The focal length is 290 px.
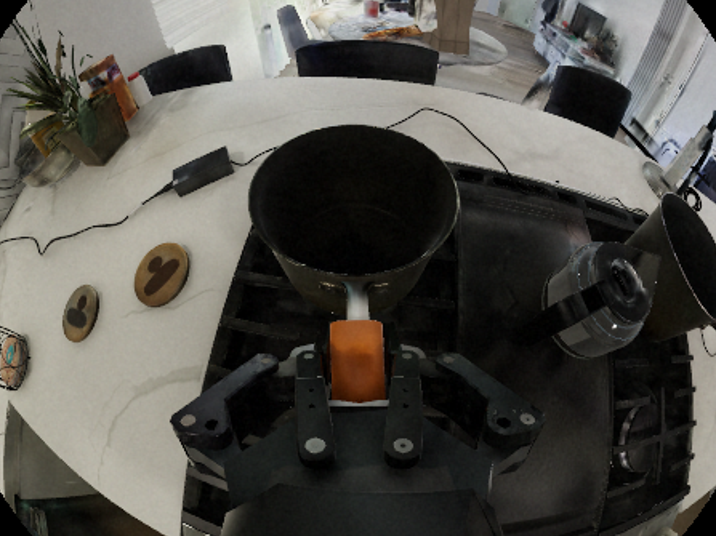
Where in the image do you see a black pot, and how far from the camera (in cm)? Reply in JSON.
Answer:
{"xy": [359, 207], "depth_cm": 35.0}

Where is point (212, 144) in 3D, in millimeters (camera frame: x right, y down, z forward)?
(-288, -244, 492)

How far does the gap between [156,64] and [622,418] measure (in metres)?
1.638

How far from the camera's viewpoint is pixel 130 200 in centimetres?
43.3

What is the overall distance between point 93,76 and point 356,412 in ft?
3.240

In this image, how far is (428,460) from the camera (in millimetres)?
75

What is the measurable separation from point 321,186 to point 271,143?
24.5 centimetres

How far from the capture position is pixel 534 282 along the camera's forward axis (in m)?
0.318

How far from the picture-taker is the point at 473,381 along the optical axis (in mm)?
107

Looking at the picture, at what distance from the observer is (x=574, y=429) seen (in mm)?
232

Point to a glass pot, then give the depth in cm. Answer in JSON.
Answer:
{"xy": [577, 306], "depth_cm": 19.9}

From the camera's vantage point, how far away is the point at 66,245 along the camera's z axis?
0.391 metres

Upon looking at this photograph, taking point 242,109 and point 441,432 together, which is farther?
point 242,109

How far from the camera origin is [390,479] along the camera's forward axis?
0.068 metres

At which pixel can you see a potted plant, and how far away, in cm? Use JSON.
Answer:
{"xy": [88, 141], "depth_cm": 38.2}

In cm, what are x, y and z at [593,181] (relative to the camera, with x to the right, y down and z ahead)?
(49.0, -17.8, 44.8)

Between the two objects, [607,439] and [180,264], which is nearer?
[607,439]

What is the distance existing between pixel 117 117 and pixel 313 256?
0.672 meters

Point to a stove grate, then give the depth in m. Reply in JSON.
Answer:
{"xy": [244, 274], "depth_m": 0.324}

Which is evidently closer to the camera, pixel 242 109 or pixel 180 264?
pixel 180 264

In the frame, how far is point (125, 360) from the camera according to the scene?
29.7 cm
